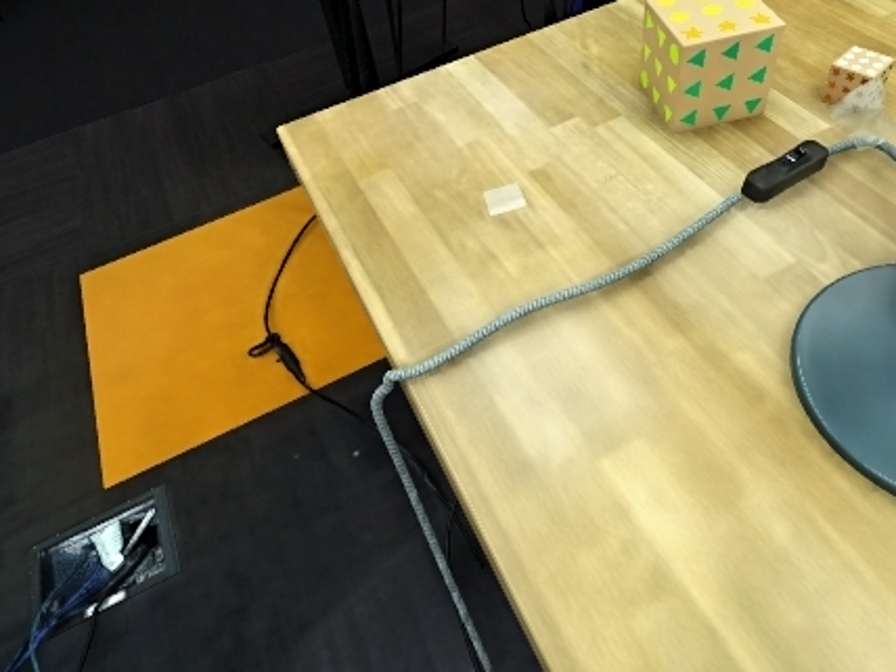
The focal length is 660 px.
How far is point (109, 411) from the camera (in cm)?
126.8
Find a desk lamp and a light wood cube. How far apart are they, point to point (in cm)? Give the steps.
Desk lamp: at (859, 384), depth ≈ 32.4 cm
Light wood cube: at (687, 32), depth ≈ 43.3 cm
Gap in the image plane ≈ 22.0 cm
Depth gap = 43.3 - 32.4 = 10.9 cm
Distance = √(gap in the image plane² + depth gap²) = √(22.0² + 10.9²) = 24.6 cm
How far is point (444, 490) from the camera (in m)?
1.087
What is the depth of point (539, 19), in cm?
203.1
